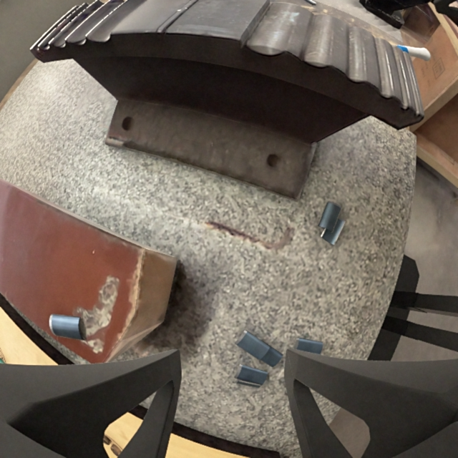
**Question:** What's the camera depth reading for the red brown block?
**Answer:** around 10.6 centimeters

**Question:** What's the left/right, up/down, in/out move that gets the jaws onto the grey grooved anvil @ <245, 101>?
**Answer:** 0.9 centimeters to the right; 14.5 centimeters up; 5.8 centimeters forward

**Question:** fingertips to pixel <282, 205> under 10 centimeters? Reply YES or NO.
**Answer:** NO

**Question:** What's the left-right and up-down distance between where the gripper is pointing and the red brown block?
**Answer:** 7.9 centimeters to the left; 2.8 centimeters up

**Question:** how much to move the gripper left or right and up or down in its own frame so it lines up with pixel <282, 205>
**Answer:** 4.1 centimeters to the right; 7.6 centimeters up

